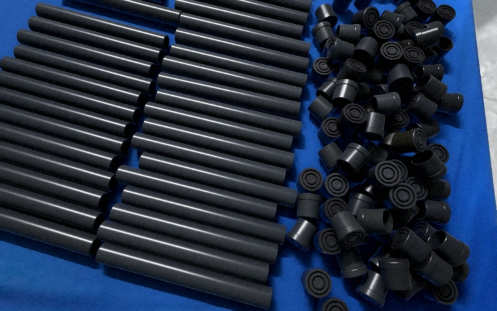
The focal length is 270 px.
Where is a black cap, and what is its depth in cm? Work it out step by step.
Position in the image: (326, 67)
Edges: (312, 66), (329, 75)
Span in pixels = √((329 − 312)² + (75 − 66)²) = 19 px
True span ≈ 3.1 cm
Depth = focal length × true span / span in pixels = 270 × 3.1 / 19 = 44.1 cm
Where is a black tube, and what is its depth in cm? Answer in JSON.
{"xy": [59, 109], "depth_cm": 39.1}
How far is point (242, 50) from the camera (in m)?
0.44
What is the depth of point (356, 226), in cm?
31.8
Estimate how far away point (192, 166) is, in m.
0.38
